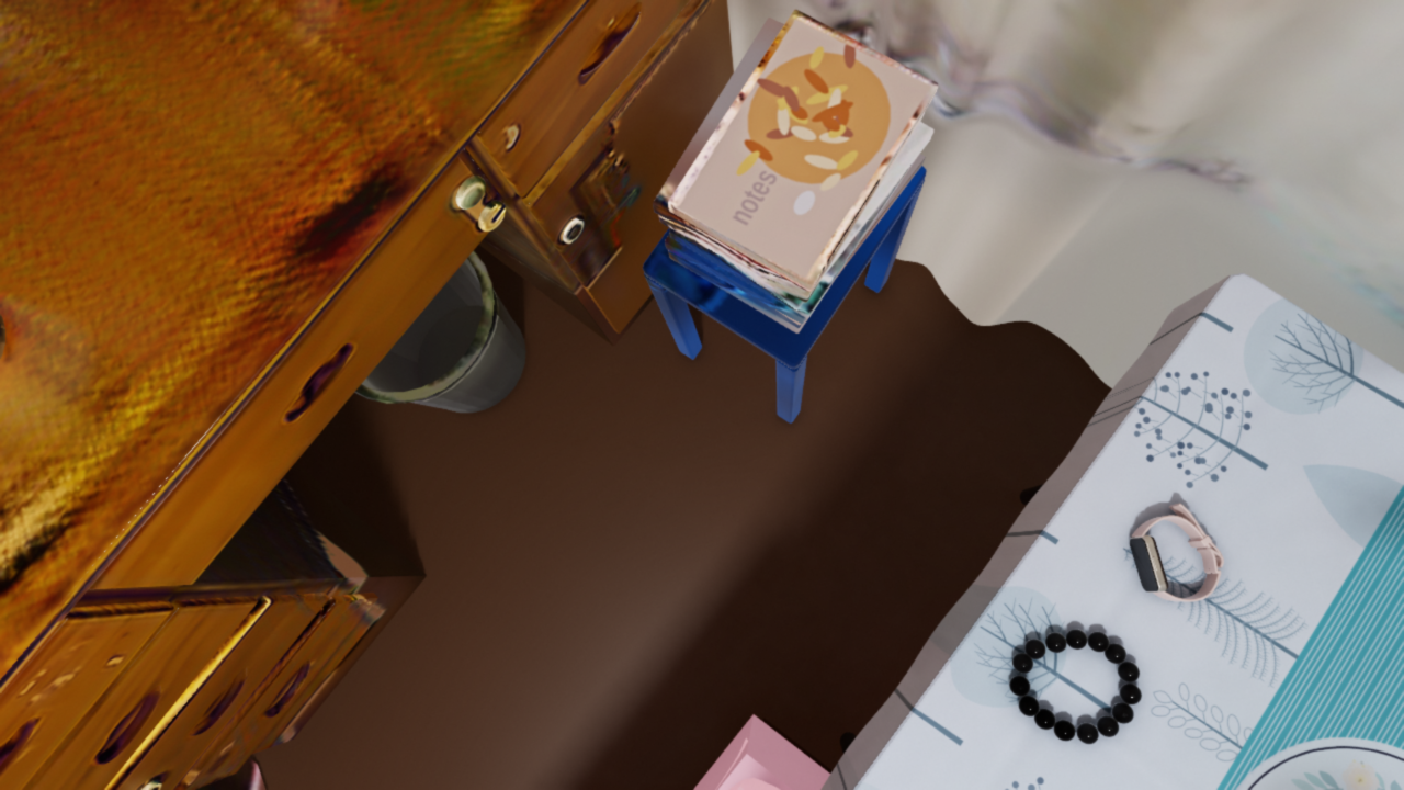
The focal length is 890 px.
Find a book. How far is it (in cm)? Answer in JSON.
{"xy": [795, 136], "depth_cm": 89.9}
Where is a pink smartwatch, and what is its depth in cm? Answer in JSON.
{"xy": [1148, 556], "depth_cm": 67.8}
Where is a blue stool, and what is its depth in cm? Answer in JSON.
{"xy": [751, 323], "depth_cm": 106.1}
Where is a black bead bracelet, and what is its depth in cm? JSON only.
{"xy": [1016, 686], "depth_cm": 68.0}
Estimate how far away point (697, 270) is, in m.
1.061
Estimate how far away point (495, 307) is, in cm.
130.3
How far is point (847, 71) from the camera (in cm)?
90.7
